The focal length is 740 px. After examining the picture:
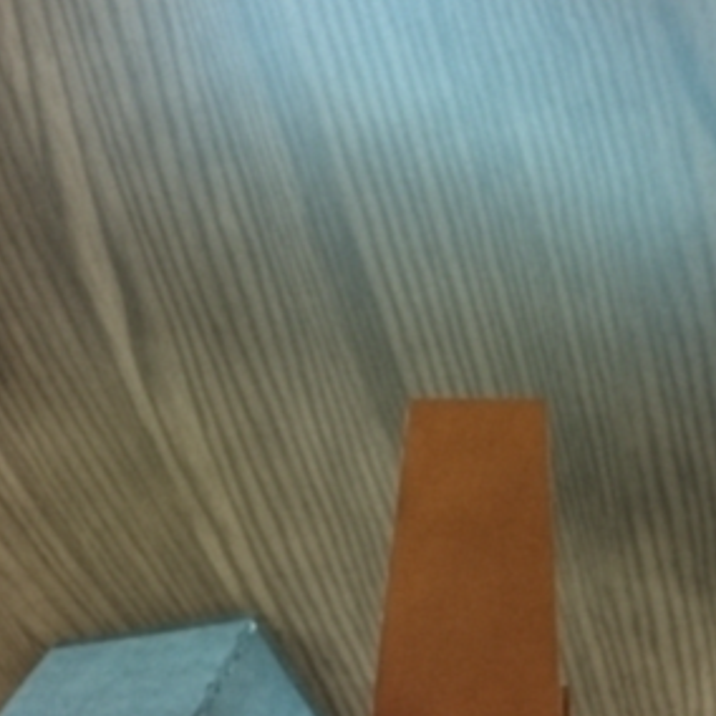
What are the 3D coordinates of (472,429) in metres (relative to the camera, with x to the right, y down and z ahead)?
(0.006, 0.004, 0.040)

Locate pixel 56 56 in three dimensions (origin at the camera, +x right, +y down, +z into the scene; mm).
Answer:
(-85, -84, 183)

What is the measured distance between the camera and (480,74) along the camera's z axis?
15.5 centimetres

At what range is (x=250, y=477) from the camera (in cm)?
21.1

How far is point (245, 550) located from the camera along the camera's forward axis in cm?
22.2

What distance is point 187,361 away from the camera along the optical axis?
203mm

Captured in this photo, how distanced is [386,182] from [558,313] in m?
0.05

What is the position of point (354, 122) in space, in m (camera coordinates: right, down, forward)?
(-0.002, -0.055, 0.167)

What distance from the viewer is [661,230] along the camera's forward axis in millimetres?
153

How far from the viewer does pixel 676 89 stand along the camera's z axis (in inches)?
5.59

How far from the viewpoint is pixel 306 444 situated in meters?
0.20

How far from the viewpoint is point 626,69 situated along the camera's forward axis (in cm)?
14.4

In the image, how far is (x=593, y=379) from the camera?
170mm
